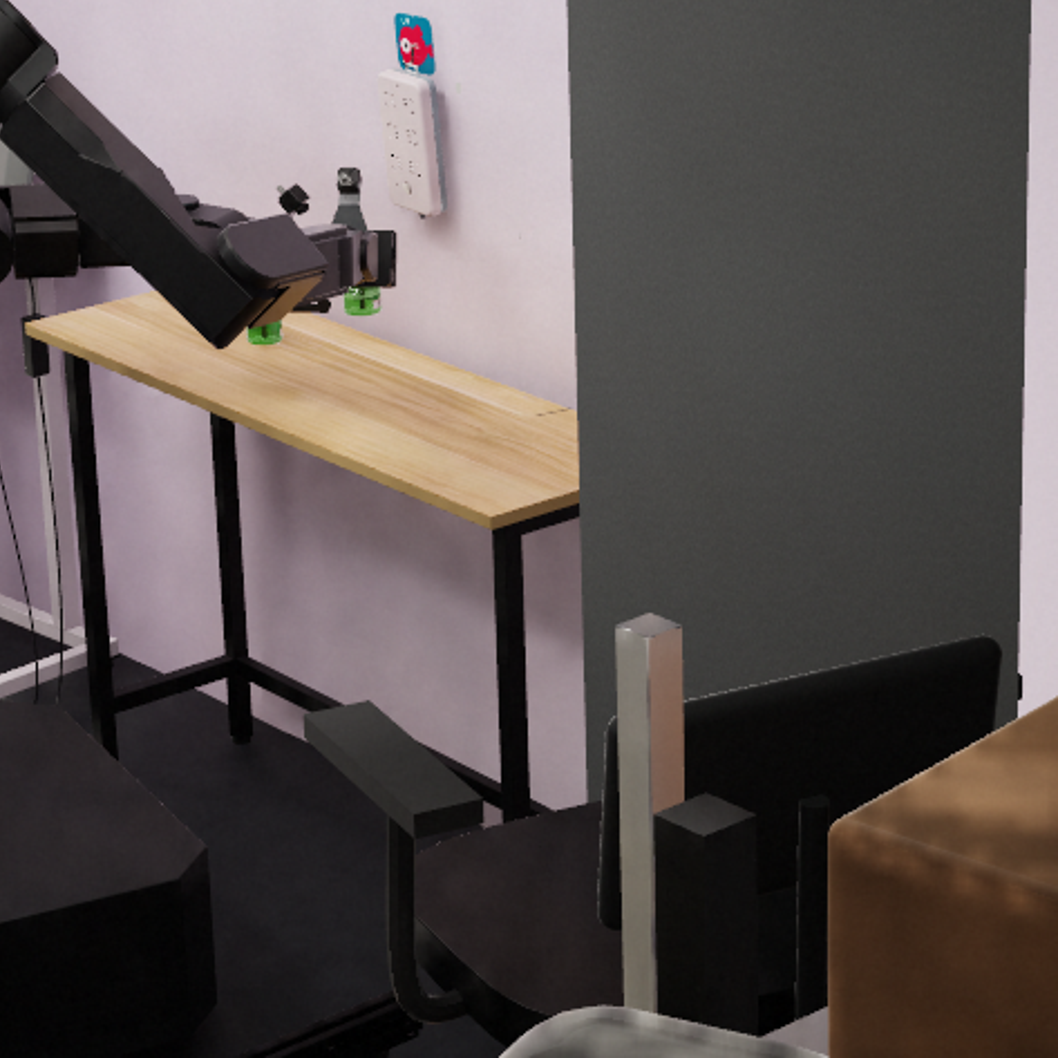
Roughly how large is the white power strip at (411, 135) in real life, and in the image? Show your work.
Physical span ≈ 19.3 cm
Edges: (404, 68), (420, 219)
Span in pixels = √((420 − 404)² + (219 − 68)²) = 152 px
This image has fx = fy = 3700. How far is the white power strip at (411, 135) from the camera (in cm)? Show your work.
Distance from the camera = focal length × physical span ÷ span in pixels = 3700 × 19.3 ÷ 152 = 469.8 cm
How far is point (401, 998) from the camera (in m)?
3.549
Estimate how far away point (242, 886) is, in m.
4.818
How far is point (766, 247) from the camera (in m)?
3.606
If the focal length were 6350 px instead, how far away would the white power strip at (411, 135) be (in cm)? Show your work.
Distance from the camera = focal length × physical span ÷ span in pixels = 6350 × 19.3 ÷ 152 = 806.3 cm
